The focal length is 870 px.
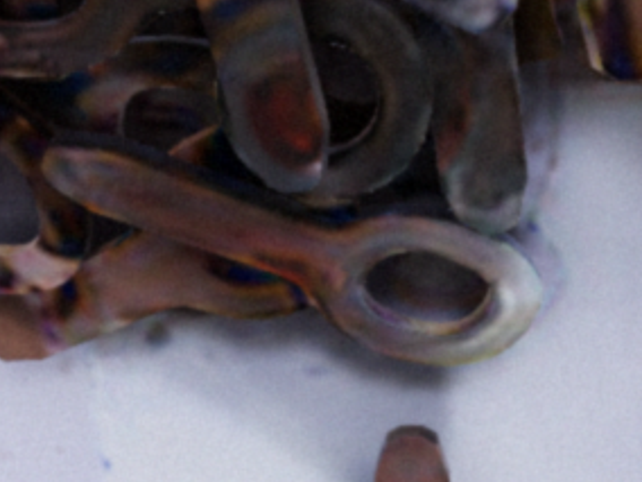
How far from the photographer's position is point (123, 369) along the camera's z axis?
0.363 feet

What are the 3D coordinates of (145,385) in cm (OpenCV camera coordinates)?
(-2.2, 1.8, 11.1)

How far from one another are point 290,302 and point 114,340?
0.026m

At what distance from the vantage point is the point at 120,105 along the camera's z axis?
0.297 ft

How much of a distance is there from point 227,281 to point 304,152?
2.2cm

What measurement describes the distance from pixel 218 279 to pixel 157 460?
3.4 centimetres

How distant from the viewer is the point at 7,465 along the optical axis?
0.119m

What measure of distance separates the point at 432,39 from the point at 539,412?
52 millimetres

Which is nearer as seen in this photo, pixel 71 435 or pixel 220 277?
pixel 220 277

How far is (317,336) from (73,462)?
1.56 inches

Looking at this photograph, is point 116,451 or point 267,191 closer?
point 267,191

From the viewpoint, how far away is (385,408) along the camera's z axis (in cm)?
11.0

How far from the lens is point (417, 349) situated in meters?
0.099

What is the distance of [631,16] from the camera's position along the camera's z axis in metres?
0.069

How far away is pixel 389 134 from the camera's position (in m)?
0.082

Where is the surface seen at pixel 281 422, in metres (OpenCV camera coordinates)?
(-0.005, 0.023, 0.112)

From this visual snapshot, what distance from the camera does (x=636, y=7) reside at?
0.226ft

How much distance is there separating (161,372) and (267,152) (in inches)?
1.63

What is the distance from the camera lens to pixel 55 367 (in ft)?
0.366

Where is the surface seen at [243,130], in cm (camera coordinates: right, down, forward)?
(-0.7, -1.0, 8.0)
